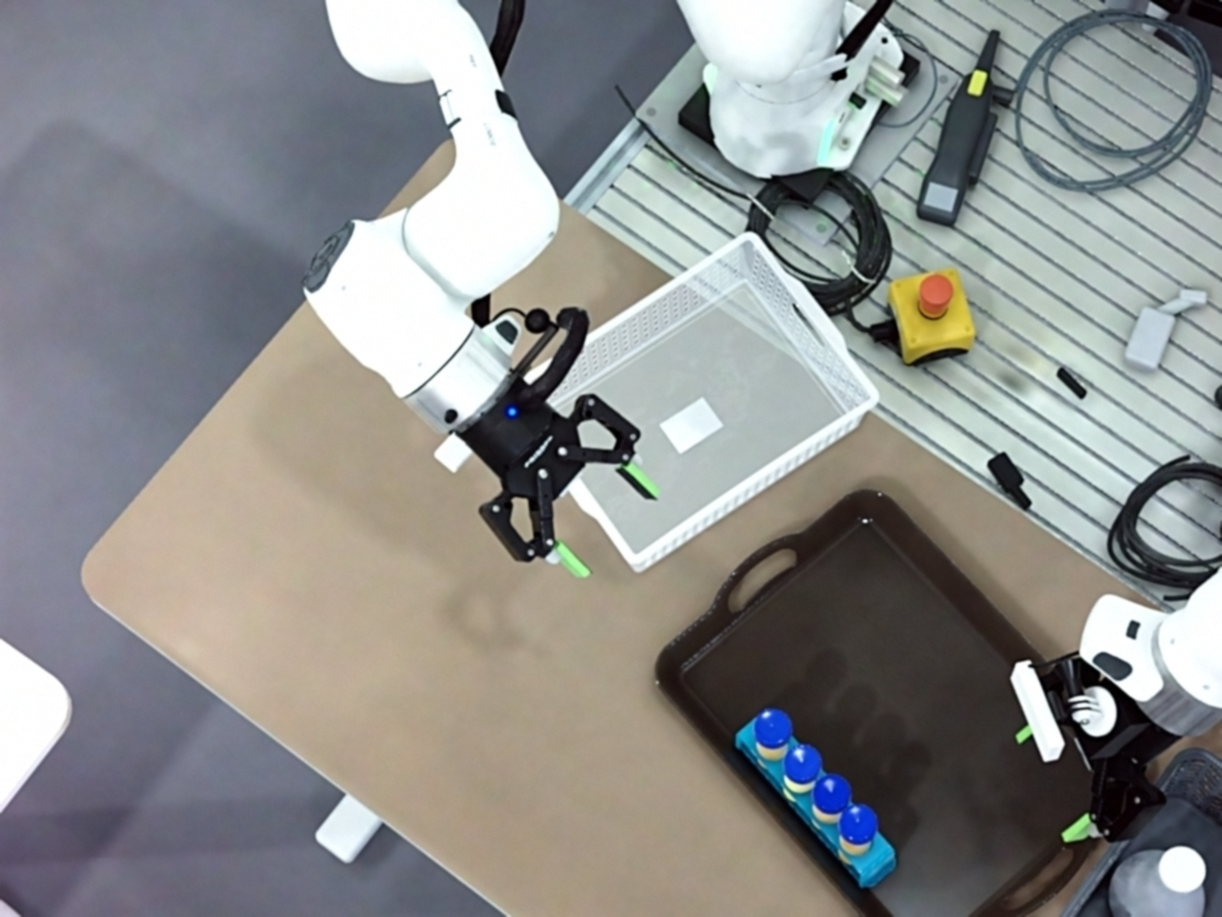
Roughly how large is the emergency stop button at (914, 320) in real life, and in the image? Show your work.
Real size ≈ 10.2 cm
Edge pixels: (871, 330), (968, 308)
Apparent size = √((968 − 871)² + (330 − 308)²) = 99 px
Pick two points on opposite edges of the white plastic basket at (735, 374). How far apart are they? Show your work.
Real size ≈ 21.5 cm
Edge pixels: (633, 305), (759, 492)
Apparent size = √((759 − 633)² + (492 − 305)²) = 225 px
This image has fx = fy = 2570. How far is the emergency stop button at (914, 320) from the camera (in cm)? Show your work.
Distance = focal length × real size / apparent size = 2570 × 10.2 / 99 = 264.8 cm
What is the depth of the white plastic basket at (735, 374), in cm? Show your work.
Distance = focal length × real size / apparent size = 2570 × 21.5 / 225 = 245.6 cm
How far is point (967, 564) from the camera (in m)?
2.45
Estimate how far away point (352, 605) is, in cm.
244.8
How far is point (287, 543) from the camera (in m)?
2.47
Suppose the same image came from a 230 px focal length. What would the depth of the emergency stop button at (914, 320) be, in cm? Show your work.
Distance = focal length × real size / apparent size = 230 × 10.2 / 99 = 23.7 cm
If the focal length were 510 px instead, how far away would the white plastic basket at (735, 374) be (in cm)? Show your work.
Distance = focal length × real size / apparent size = 510 × 21.5 / 225 = 48.7 cm
